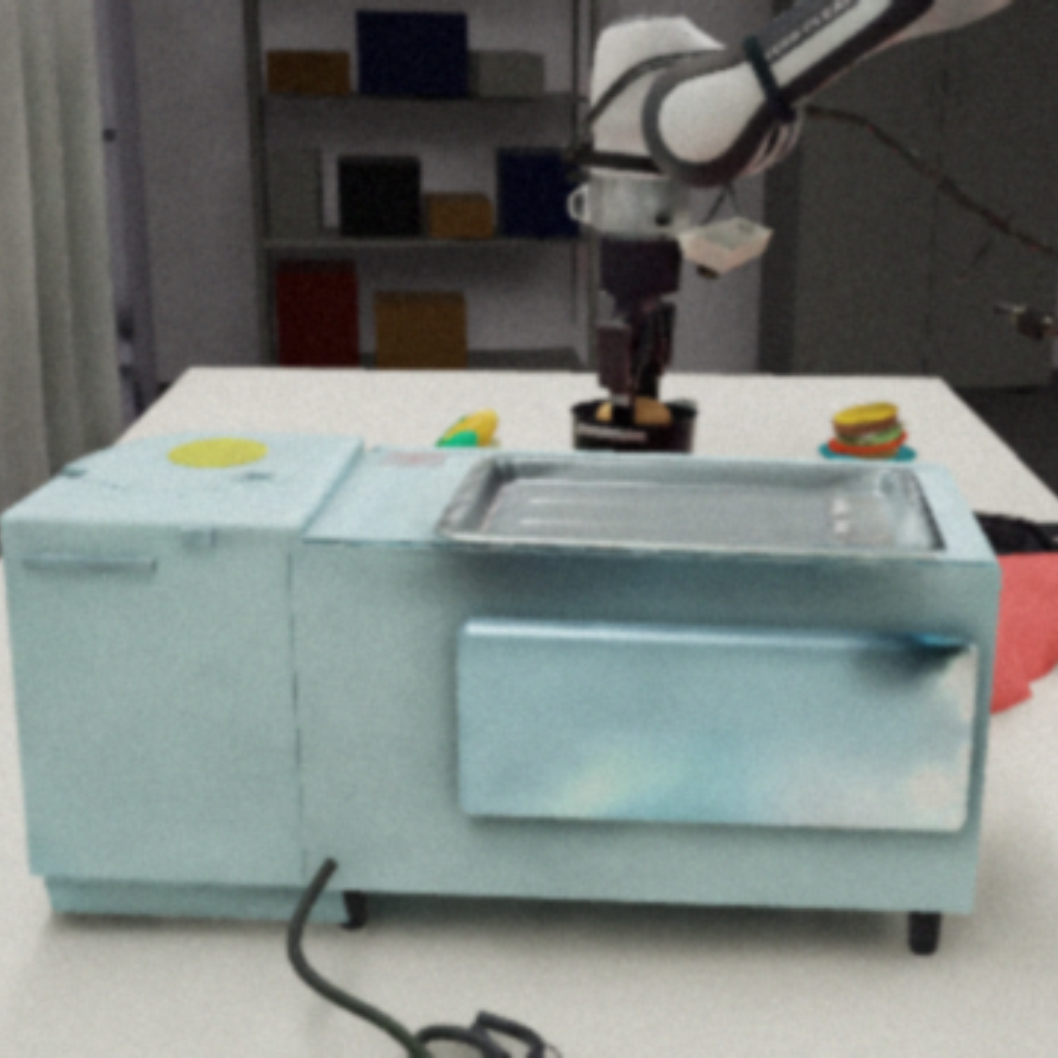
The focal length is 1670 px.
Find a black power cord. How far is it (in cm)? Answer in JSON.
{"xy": [321, 988], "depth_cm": 71.2}
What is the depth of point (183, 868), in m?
0.793
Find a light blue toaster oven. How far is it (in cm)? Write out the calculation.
Location: (177, 700)
Edge pixels: (12, 667), (990, 712)
Size in the image = √((990 − 12)² + (712 − 667)²) = 979 px
Actual size ≈ 44.5 cm
Distance = focal length × actual size / size in the image = 1670 × 44.5 / 979 = 75.9 cm
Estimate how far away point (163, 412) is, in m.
1.810
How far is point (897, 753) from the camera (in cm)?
75.1
